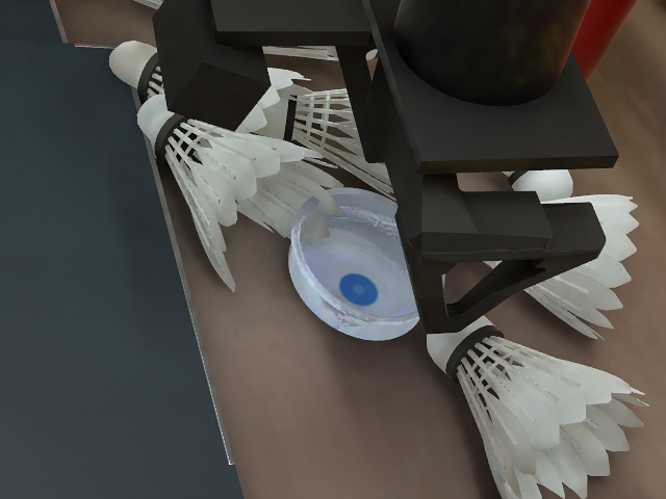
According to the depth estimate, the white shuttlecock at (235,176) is 0.486 meters from the camera.
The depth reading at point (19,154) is 0.494 meters.
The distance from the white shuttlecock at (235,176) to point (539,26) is 0.142 meters.
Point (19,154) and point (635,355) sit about 0.263 meters from each other.
